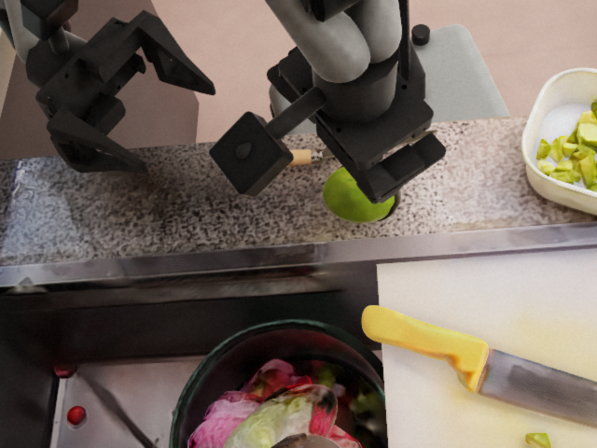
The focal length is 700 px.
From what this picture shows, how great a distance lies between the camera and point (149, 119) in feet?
4.737

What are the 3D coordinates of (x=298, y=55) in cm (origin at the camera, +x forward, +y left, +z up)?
(50.4, 0.0, 12.1)

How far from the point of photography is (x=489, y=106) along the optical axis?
1.445 m

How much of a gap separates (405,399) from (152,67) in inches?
41.97

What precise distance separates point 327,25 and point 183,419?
447 millimetres

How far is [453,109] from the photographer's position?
4.773 feet

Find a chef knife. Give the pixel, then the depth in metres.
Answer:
(552, 385), 0.598 metres

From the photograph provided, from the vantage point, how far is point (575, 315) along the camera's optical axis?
2.035 ft

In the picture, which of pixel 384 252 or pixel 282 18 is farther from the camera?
pixel 384 252

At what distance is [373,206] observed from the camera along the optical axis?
636mm

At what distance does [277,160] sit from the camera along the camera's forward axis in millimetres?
457

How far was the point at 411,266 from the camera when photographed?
0.659 m

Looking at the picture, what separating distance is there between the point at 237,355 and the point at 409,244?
22.5 cm

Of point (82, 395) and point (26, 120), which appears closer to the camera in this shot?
point (82, 395)

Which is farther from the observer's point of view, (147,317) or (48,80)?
(147,317)

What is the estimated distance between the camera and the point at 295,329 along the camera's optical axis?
2.365 ft

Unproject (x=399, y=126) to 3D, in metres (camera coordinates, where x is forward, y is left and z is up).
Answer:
(0.477, -0.069, 0.066)

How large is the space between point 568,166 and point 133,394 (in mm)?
568
